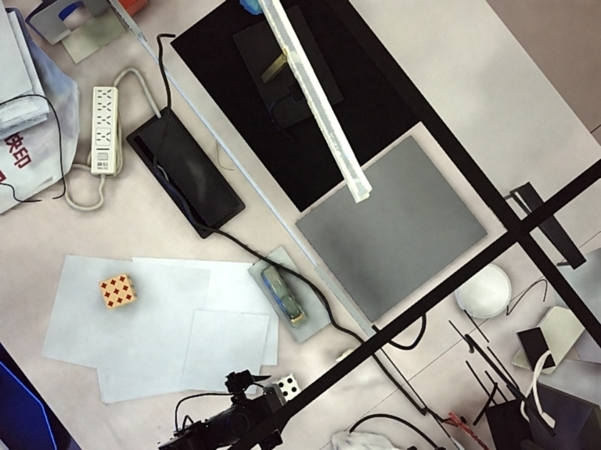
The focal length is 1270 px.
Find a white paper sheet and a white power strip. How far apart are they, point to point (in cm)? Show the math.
White paper sheet: at (163, 339), depth ≈ 257.2 cm
White power strip: at (109, 148), depth ≈ 254.7 cm
Difference in the image plane ≈ 40.0 cm
Depth difference = 257.2 − 254.7 = 2.5 cm
Distance = √(difference in the image plane² + depth difference²) = √(40.0² + 2.5²) = 40.1 cm
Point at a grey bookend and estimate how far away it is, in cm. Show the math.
Location: (79, 39)
Opposite edges: (49, 42), (108, 5)
Span in the image = √((108 − 49)² + (42 − 5)²) = 70 px
Actual span ≈ 14.1 cm
Distance from the camera = focal length × actual span / span in the image = 1270 × 14.1 / 70 = 255.8 cm
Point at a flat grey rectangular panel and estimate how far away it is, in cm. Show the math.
Location: (404, 241)
Opposite edges: (333, 273), (449, 184)
Span in the image = √((449 − 333)² + (273 − 184)²) = 146 px
Actual span ≈ 29.6 cm
Distance from the camera = focal length × actual span / span in the image = 1270 × 29.6 / 146 = 257.5 cm
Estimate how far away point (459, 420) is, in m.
2.487
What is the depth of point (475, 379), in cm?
257.1
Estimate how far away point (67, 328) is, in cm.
257.3
